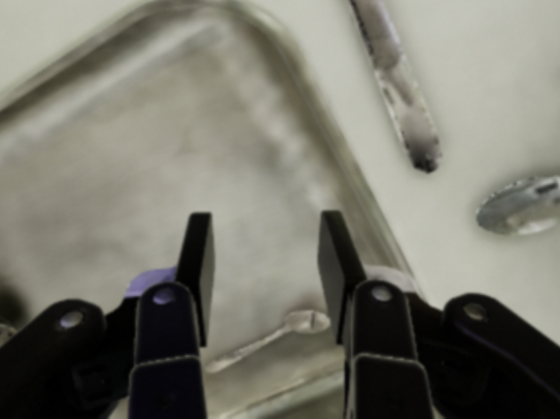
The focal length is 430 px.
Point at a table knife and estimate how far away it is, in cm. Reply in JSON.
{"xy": [391, 59], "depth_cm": 17.4}
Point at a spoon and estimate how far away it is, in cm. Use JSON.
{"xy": [540, 196], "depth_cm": 21.8}
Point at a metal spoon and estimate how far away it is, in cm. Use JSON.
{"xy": [303, 319], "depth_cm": 44.7}
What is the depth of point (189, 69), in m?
0.305
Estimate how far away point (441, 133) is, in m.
0.199
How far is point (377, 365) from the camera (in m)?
0.073
